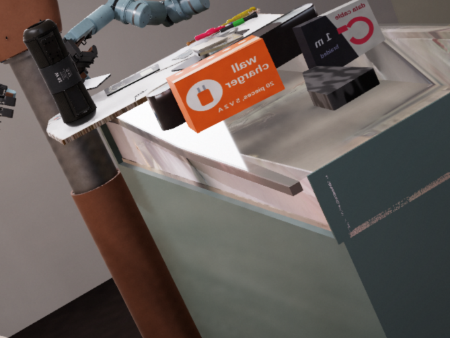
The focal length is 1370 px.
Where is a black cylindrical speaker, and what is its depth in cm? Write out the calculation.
Position in the image: (83, 105)
Endpoints: (40, 34), (84, 123)
Apparent size = √((84 − 40)² + (123 − 34)²) = 99 px
Real size ≈ 23.7 cm
Depth = focal length × real size ÷ apparent size = 1370 × 23.7 ÷ 99 = 328.0 cm
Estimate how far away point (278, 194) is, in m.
2.457
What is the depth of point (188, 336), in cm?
391.7
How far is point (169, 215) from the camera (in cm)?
317.6
